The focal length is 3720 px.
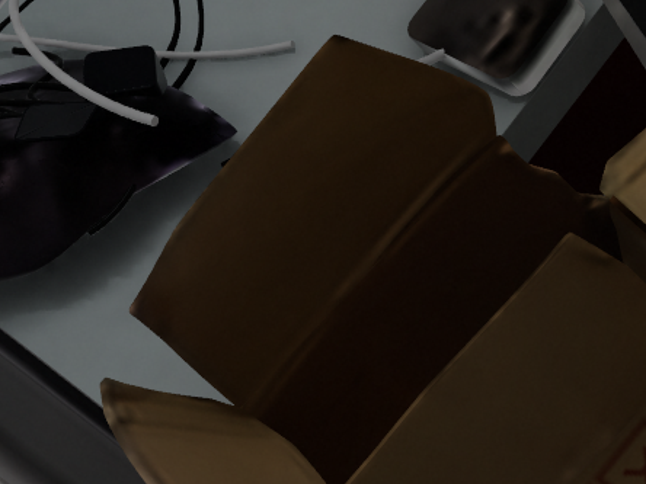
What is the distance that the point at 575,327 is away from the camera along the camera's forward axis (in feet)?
3.957

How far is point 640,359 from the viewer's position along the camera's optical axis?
1227 mm

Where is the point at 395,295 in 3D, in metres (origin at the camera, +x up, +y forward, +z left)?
(-0.019, 1.327, -0.026)

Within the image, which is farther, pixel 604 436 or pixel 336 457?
pixel 336 457

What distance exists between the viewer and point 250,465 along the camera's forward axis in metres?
1.255

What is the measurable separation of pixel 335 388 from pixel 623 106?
38.4 centimetres

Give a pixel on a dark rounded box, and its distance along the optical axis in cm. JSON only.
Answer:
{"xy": [488, 18], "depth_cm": 147.3}

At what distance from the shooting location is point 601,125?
167.8 centimetres

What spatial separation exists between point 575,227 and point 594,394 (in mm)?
135

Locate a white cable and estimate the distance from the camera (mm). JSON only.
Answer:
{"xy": [56, 71], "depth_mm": 1438}

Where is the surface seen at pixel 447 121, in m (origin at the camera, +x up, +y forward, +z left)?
(0.041, 1.265, -0.042)

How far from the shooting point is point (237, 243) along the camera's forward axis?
126.9 cm

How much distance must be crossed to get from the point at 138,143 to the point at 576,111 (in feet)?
0.845

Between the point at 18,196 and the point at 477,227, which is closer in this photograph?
the point at 477,227

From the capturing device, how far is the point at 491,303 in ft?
4.485

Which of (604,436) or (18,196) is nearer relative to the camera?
(604,436)

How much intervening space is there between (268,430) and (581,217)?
0.147 metres

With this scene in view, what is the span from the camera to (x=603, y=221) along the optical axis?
4.439ft

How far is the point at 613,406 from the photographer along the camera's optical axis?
48.37 inches
